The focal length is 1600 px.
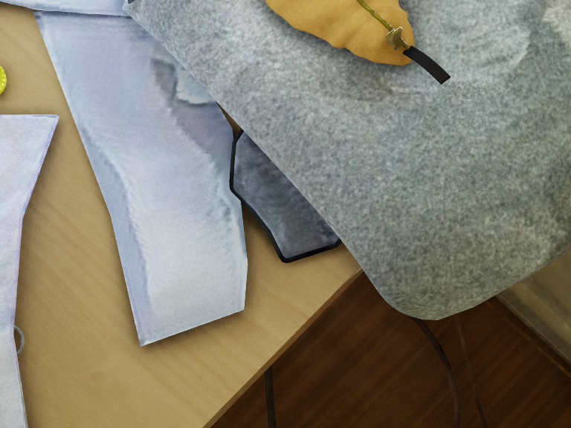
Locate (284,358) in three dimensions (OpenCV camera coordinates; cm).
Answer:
(-0.1, 17.6, 195.1)

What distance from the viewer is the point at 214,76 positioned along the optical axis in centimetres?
119.3

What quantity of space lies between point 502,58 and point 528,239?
5.37 inches

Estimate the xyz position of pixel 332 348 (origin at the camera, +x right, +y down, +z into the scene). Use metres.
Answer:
(0.058, 0.164, 1.956)

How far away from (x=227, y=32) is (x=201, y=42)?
0.073 feet

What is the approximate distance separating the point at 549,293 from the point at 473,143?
763 millimetres

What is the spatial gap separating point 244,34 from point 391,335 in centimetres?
84.4

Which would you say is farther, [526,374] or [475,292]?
[526,374]

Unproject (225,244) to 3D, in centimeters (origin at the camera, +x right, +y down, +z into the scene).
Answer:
(-4.5, 2.3, 120.4)

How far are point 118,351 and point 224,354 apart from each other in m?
0.08

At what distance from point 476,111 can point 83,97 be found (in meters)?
0.31

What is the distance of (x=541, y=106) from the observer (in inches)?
46.44

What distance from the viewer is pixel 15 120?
1.23 meters

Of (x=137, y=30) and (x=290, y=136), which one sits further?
(x=137, y=30)

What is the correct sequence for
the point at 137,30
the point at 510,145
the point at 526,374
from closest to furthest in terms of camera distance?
1. the point at 510,145
2. the point at 137,30
3. the point at 526,374

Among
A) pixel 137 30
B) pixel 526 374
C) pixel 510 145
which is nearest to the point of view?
pixel 510 145

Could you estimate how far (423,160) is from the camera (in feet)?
3.82

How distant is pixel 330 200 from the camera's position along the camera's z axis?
117.3cm

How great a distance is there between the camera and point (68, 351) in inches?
47.15

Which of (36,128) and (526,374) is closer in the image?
(36,128)

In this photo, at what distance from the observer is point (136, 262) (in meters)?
1.20

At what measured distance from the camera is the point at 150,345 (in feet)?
3.94

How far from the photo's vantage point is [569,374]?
1.95m
